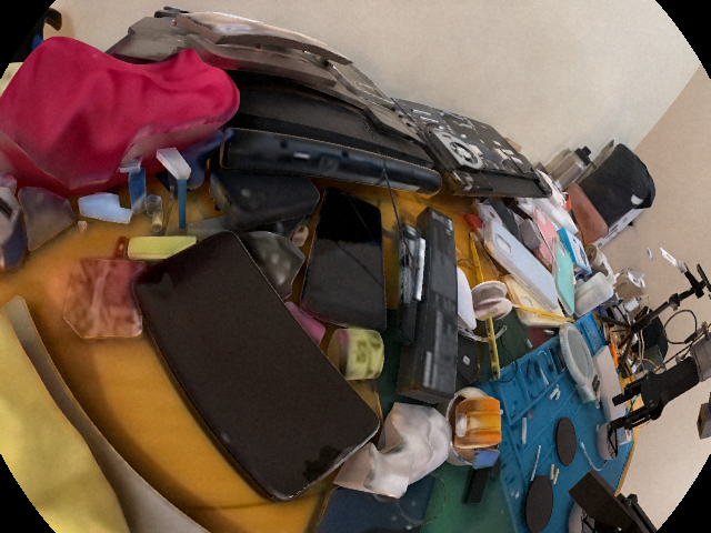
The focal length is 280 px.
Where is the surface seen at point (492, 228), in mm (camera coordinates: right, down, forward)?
(205, -57, 377)

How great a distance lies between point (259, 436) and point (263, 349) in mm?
50

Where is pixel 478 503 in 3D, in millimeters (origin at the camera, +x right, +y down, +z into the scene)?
(96, 186, 145)

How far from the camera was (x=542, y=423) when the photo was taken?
22.6 centimetres

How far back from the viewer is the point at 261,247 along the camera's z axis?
18.1cm

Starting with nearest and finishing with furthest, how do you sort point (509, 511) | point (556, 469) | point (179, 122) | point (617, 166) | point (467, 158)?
point (179, 122) < point (509, 511) < point (556, 469) < point (467, 158) < point (617, 166)

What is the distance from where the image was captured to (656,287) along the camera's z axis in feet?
2.108

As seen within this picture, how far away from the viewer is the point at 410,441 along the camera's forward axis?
5.45 inches

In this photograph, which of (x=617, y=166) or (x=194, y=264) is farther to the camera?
(x=617, y=166)

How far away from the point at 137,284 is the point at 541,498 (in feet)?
1.278

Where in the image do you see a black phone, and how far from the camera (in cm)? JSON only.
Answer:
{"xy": [260, 352], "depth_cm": 14.3}

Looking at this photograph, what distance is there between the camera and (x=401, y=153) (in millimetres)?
264

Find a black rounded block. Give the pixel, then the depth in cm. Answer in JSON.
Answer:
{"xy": [281, 191], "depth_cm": 19.3}

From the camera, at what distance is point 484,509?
0.483 feet

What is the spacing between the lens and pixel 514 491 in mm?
164

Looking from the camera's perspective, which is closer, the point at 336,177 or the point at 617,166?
the point at 336,177

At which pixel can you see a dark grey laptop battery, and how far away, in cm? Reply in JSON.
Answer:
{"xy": [436, 351], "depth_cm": 17.9}

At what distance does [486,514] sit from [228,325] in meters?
0.248

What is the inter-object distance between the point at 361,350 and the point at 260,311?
65 millimetres

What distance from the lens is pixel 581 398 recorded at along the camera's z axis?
0.283 metres
